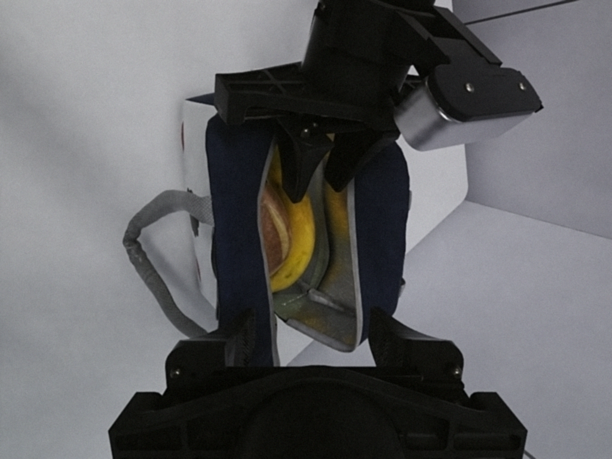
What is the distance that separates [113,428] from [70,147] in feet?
0.94

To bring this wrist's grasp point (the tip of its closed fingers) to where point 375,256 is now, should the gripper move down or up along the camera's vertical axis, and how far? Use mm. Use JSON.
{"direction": "up", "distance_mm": 35}

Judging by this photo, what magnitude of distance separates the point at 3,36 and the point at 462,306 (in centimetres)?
65.7

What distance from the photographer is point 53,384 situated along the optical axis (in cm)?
35.3

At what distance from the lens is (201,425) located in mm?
112

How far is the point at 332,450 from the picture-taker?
7.9cm

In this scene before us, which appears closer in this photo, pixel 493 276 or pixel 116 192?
pixel 116 192

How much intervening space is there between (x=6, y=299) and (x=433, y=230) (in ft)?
2.33

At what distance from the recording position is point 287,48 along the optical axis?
1.249 feet

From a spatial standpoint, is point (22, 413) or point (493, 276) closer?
point (22, 413)

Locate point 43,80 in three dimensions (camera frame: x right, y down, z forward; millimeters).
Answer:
(-230, -131, 271)

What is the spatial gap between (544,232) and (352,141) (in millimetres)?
568

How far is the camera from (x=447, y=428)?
10.7 centimetres

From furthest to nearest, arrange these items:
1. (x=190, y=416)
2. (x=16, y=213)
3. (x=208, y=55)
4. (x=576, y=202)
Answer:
1. (x=576, y=202)
2. (x=208, y=55)
3. (x=16, y=213)
4. (x=190, y=416)

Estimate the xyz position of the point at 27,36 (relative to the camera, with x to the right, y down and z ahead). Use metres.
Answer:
(-0.232, -0.160, 0.258)

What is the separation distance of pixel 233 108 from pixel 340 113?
0.190 feet

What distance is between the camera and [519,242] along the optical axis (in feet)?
1.97

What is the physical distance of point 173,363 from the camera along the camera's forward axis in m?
0.12

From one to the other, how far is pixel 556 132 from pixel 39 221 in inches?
29.26

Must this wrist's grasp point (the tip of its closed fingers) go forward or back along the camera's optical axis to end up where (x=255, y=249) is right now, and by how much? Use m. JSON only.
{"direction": "forward", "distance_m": 0.037}

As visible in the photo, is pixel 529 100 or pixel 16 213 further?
pixel 16 213

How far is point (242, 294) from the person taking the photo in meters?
0.23

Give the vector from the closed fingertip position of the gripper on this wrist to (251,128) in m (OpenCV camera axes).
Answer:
(-0.040, -0.127, 0.008)

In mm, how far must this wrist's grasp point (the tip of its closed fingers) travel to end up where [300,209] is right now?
158

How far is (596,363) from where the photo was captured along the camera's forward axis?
412 mm

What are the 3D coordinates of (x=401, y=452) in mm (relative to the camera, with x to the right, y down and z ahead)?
(29, 68, 95)

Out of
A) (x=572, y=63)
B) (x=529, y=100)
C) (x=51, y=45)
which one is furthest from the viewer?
(x=572, y=63)
